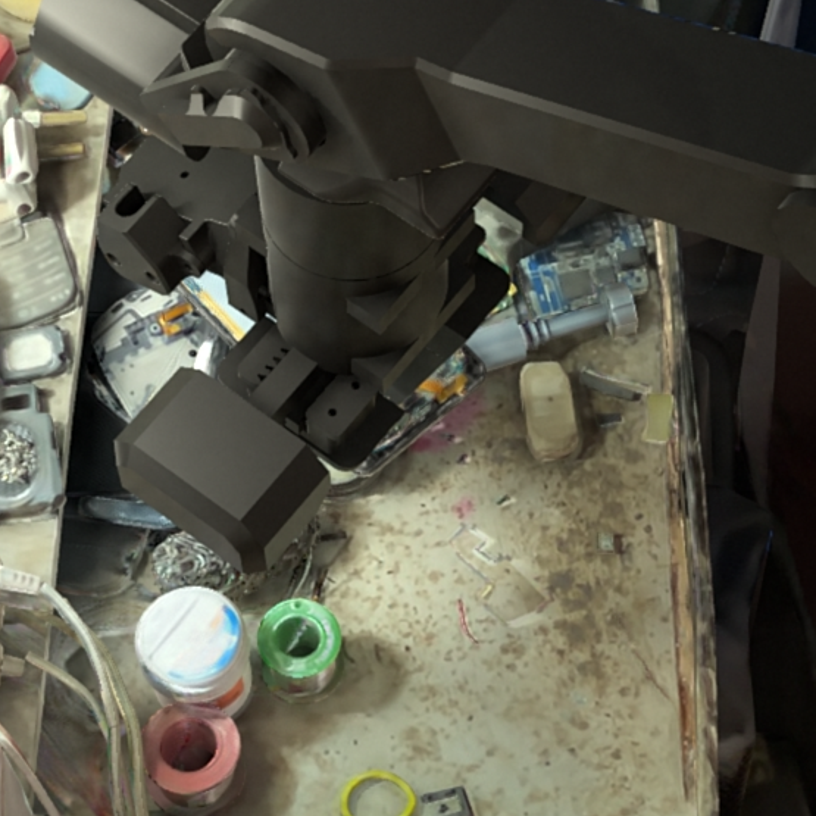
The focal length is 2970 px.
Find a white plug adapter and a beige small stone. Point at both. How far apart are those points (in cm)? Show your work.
White plug adapter: pixel (11, 169), depth ≈ 106.7 cm
Beige small stone: pixel (540, 408), depth ≈ 108.2 cm
Difference in the image plane ≈ 21.0 cm
Depth difference = 108.2 − 106.7 = 1.5 cm
Straight-line distance = √(difference in the image plane² + depth difference²) = √(21.0² + 1.5²) = 21.1 cm
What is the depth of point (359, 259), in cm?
88.4
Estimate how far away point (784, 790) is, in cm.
154.9
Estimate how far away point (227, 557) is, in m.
0.944
